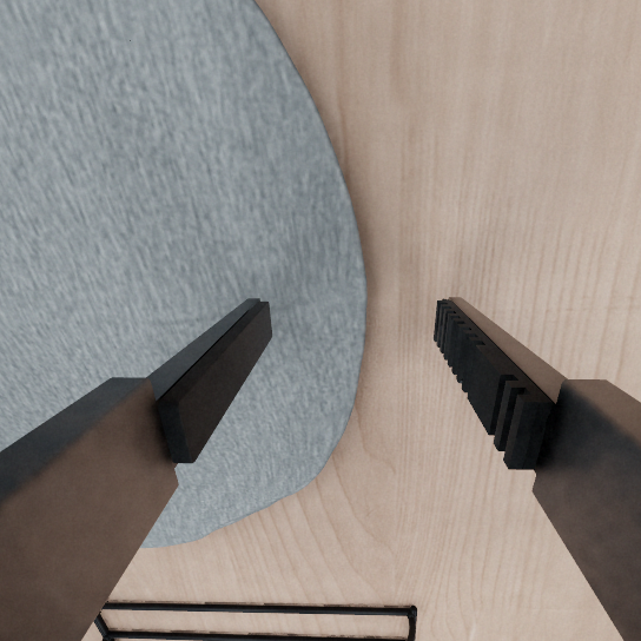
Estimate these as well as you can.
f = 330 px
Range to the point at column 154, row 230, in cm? 11.0 centimeters
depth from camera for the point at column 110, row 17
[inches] 3.7 inches
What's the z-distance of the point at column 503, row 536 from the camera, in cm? 14.5 centimeters
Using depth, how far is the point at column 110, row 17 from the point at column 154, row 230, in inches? 2.0 inches
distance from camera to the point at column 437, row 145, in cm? 9.8 centimeters
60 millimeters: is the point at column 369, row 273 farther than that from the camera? yes
